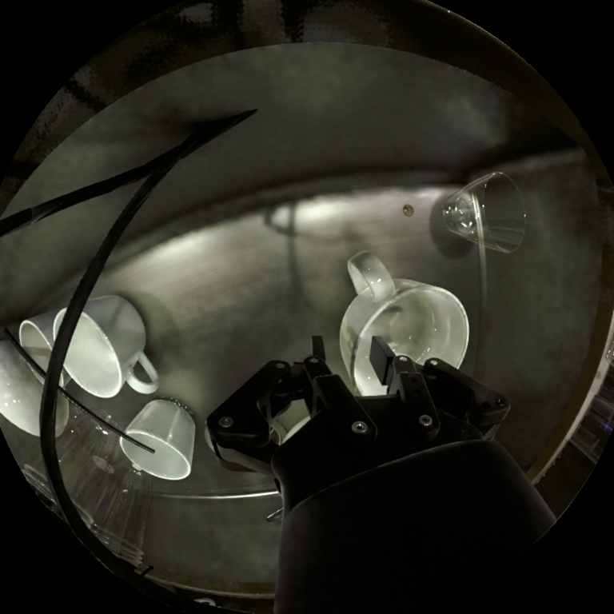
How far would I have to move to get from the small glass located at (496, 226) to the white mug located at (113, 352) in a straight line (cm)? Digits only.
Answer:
37.7
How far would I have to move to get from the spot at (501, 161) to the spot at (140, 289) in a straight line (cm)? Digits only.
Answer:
39.4
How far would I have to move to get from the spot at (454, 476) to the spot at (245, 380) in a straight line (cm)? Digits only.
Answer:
23.4
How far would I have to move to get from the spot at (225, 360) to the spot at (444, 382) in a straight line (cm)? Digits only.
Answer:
20.2
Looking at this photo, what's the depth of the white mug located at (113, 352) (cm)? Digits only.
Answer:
13.1
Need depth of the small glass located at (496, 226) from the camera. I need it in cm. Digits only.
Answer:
17.3
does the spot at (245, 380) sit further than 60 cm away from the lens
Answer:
no
